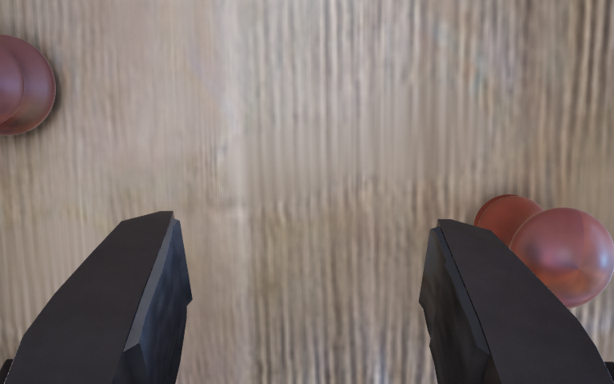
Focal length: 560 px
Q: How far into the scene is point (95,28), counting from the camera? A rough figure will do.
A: Approximately 20 cm.
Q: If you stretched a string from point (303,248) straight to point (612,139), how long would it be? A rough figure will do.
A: About 12 cm, straight-line.
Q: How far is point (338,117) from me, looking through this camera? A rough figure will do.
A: It's roughly 20 cm from the lens.
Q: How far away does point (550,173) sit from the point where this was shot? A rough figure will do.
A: About 20 cm from the camera.
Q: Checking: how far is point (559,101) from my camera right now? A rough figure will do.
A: It's roughly 20 cm from the lens.
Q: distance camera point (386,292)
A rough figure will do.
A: Roughly 21 cm.
